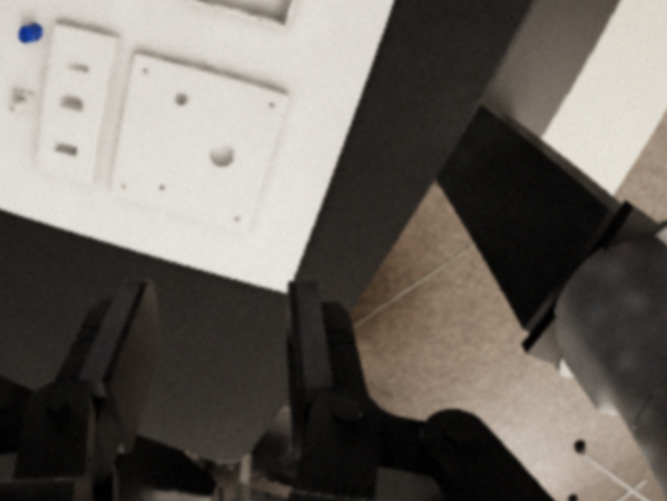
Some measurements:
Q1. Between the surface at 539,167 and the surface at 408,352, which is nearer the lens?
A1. the surface at 539,167

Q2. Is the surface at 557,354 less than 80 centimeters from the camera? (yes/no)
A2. yes

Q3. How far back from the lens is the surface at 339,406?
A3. 8.2 centimeters

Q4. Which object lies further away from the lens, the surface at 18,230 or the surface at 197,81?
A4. the surface at 18,230

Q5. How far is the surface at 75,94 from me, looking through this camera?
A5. 31.6 centimeters

